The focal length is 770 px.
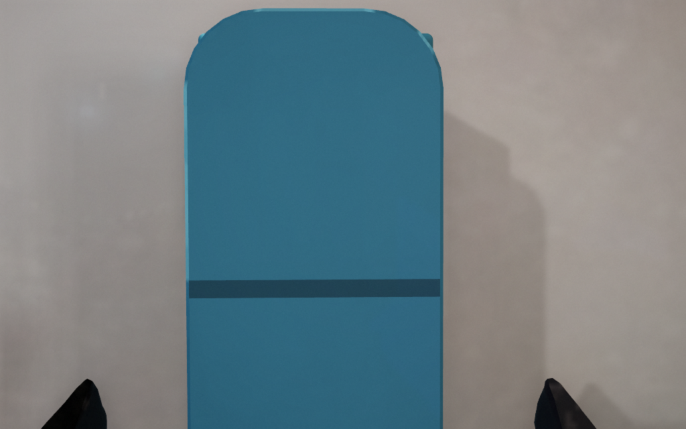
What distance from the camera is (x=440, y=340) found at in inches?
3.27

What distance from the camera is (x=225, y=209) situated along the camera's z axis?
0.08m

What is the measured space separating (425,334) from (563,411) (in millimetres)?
27

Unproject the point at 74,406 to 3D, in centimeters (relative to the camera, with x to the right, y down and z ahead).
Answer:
(-3.5, 2.5, 9.9)

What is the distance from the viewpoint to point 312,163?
0.269 ft

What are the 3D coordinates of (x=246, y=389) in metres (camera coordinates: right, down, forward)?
(-0.010, 0.019, 0.083)

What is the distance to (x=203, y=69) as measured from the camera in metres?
0.08

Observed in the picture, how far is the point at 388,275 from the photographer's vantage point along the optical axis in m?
0.08

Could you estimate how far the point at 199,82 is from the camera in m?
0.08

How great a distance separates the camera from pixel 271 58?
0.267 ft

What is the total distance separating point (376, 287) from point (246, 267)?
0.046 feet

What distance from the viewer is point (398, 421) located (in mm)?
83

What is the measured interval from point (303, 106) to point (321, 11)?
0.01 metres
